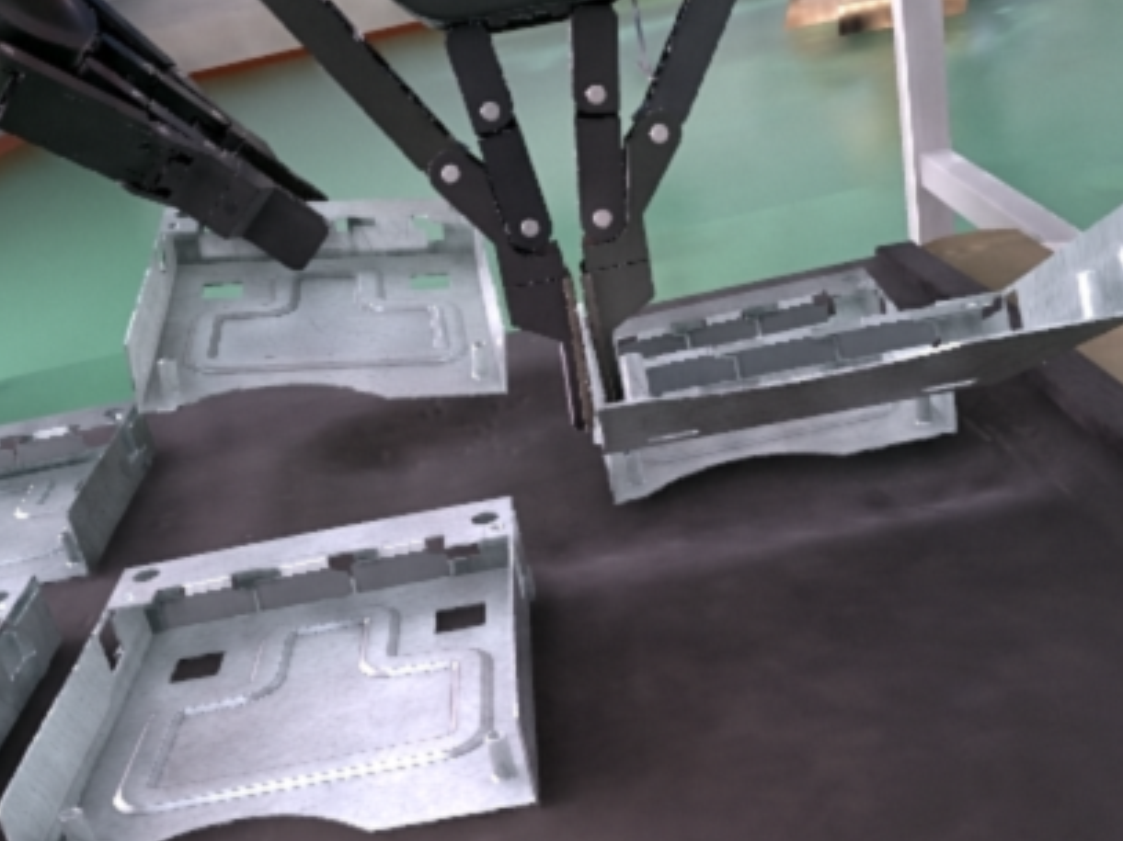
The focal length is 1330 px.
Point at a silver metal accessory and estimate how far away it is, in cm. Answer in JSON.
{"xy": [324, 310], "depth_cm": 46.7}
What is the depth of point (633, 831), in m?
0.275
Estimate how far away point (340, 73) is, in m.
0.287
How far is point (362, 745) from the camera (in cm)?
31.9
